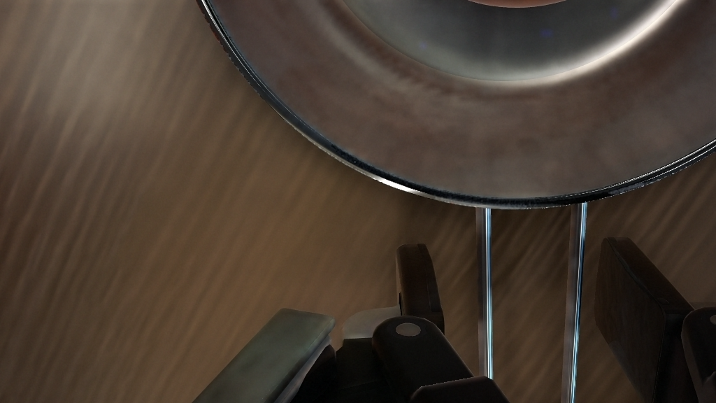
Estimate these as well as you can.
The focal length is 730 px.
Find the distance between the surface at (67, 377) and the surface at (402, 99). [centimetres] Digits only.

12

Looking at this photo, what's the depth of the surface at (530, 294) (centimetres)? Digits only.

18

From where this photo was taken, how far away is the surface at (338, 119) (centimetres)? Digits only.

15

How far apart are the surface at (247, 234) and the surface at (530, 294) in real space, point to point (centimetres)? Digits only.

7

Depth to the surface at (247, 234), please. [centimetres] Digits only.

18

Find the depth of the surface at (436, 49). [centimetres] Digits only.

16

